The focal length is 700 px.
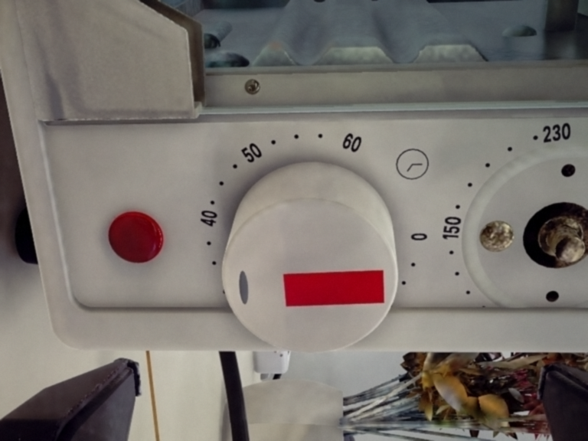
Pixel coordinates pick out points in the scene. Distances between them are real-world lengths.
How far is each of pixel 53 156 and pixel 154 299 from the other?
0.039 m

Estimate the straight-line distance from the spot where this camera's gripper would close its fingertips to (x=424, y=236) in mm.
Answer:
58

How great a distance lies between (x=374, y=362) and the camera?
2.371 ft

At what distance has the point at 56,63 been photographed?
0.137 meters

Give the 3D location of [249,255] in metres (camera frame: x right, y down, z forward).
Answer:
(-0.008, 0.007, 0.132)

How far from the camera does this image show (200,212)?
0.151m

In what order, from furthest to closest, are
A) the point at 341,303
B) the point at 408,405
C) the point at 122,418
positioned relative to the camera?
the point at 408,405, the point at 341,303, the point at 122,418

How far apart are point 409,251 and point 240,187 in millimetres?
39

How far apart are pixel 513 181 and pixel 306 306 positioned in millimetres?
50

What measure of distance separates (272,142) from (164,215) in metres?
0.029

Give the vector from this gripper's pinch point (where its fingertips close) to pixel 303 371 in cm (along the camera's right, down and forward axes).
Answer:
(0.5, 13.2, 63.0)

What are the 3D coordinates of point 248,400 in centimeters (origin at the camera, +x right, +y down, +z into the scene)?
(-3.1, 12.1, 47.3)

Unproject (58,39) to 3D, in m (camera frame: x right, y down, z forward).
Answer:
(-0.045, -0.035, 0.135)

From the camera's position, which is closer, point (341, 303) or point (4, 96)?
point (341, 303)

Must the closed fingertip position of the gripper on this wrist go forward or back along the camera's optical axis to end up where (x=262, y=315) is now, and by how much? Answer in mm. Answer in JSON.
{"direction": "forward", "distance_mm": 36}

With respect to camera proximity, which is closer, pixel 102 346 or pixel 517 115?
pixel 517 115

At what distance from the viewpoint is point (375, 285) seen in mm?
133

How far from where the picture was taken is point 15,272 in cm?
18.0

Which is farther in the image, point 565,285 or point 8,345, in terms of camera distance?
point 8,345

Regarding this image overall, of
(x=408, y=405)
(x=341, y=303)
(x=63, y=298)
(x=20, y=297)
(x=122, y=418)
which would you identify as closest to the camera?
(x=122, y=418)

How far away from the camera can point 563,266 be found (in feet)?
0.494

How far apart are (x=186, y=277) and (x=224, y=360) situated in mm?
101

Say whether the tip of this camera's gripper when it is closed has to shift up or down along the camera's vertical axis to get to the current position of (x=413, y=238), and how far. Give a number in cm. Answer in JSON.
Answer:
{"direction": "up", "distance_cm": 2.2}

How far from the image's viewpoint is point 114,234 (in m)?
0.152

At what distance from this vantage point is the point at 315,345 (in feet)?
0.456

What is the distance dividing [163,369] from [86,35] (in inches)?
8.42

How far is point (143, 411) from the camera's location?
0.292 meters
